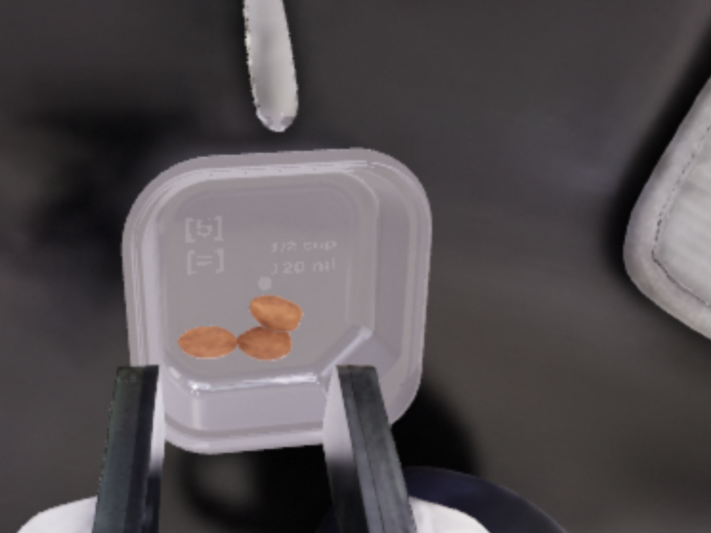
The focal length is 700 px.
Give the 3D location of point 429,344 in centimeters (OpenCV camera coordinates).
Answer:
(2.4, 2.9, 26.3)

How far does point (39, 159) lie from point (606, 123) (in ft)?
0.61

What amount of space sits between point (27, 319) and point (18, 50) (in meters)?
0.09

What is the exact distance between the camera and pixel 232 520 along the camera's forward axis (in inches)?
10.31

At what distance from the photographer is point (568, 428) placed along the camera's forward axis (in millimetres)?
294

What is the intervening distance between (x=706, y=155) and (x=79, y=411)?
22.8cm

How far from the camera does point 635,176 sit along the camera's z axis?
0.875 feet

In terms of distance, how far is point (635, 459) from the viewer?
0.31 metres

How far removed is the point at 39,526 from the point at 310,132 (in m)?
0.16

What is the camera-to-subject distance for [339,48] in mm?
220

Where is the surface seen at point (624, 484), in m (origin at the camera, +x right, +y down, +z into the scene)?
(0.105, 0.089, 0.312)

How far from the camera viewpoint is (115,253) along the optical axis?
216 mm

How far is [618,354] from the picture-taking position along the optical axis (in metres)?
0.29

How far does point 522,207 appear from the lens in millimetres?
257

